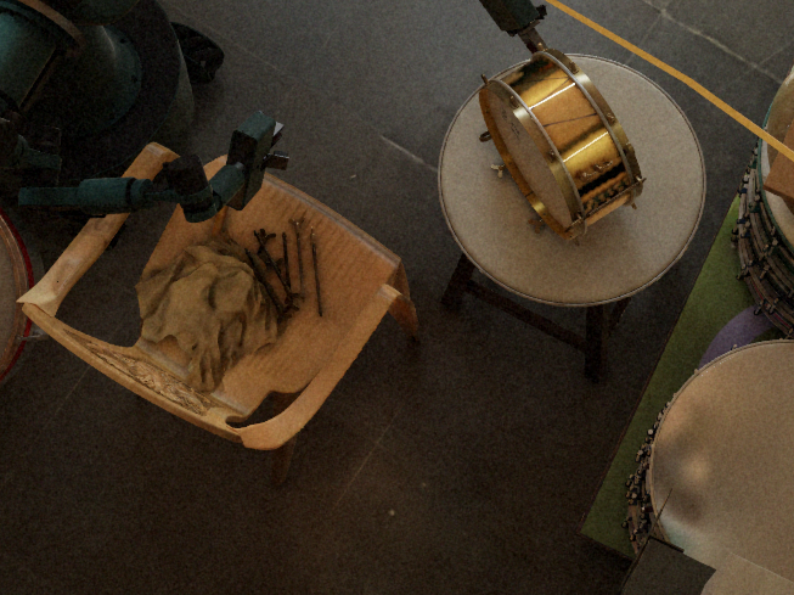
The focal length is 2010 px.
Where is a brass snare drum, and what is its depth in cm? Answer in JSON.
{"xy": [552, 113], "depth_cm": 342.6}
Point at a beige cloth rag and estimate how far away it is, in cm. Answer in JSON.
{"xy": [210, 286], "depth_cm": 366.8}
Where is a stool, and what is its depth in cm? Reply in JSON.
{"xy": [600, 330], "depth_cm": 388.8}
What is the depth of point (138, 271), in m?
4.094
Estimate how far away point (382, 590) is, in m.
3.960
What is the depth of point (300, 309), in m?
3.705
